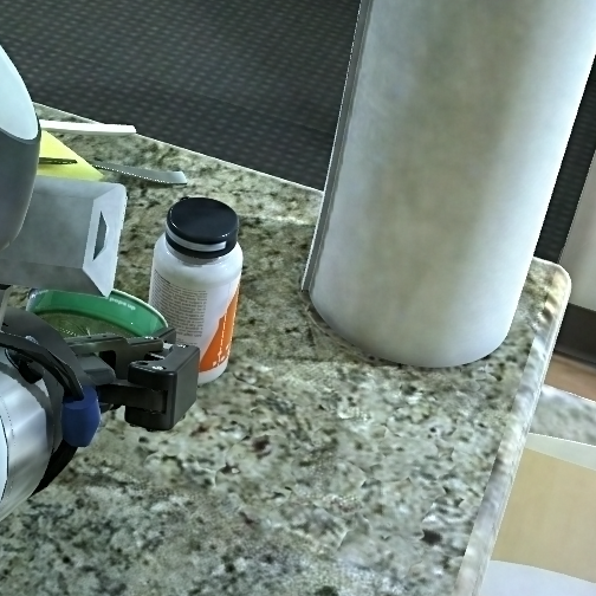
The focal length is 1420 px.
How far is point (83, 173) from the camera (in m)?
0.948
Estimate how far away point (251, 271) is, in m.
0.924
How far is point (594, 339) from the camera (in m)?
2.431
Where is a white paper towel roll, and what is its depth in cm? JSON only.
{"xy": [464, 168], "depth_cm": 78.1}
